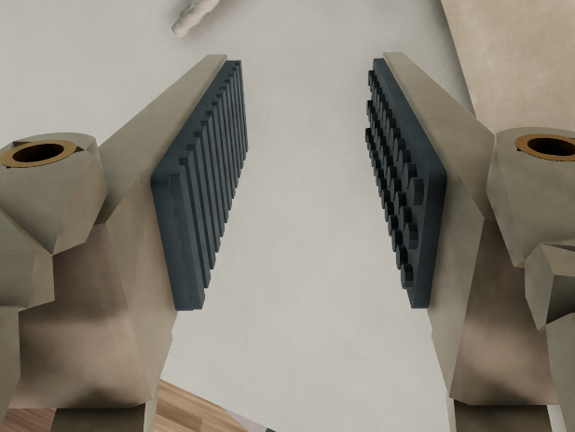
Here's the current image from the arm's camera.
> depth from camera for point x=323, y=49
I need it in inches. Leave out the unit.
5.5
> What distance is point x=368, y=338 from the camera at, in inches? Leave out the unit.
6.8
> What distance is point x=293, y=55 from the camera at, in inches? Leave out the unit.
5.6
